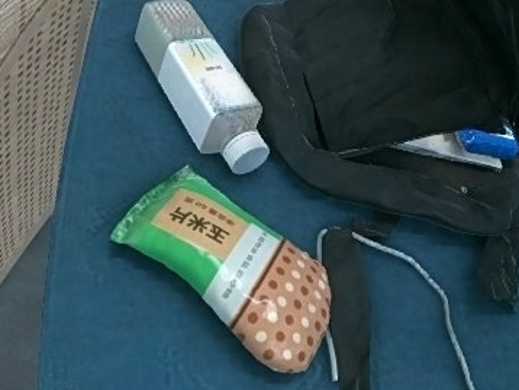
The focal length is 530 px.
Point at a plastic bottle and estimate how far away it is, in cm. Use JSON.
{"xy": [186, 51], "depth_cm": 46.1}
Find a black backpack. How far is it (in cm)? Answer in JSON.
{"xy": [332, 81], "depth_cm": 56.5}
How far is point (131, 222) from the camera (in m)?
0.37
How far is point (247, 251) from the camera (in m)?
0.37
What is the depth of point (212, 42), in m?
0.48
